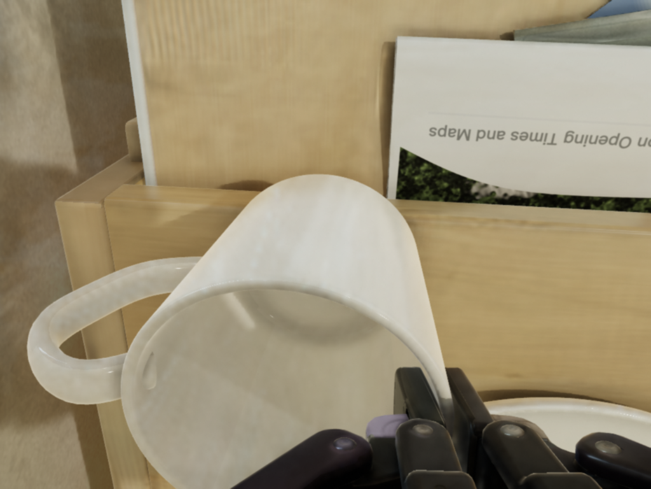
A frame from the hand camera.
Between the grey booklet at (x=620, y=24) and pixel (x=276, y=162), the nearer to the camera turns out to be the grey booklet at (x=620, y=24).
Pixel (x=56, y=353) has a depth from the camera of 6.0 inches.
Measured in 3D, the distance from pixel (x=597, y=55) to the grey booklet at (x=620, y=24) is 0.6 inches.
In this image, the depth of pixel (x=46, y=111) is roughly 15.5 inches.
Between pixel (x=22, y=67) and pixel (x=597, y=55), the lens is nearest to pixel (x=597, y=55).
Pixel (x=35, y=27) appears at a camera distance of 14.7 inches.
